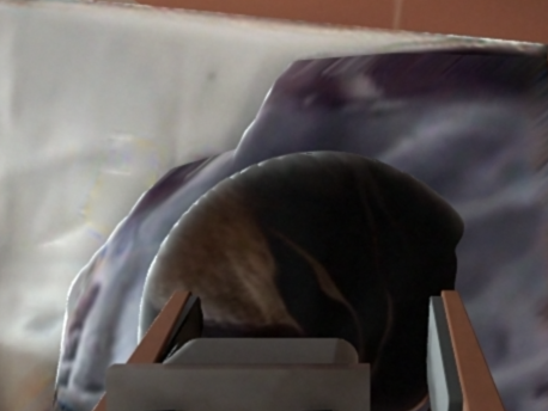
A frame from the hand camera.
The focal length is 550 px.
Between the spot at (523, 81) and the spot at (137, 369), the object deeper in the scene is the spot at (523, 81).
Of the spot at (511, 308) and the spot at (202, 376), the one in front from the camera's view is the spot at (202, 376).
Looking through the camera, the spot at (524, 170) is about 189 mm away.
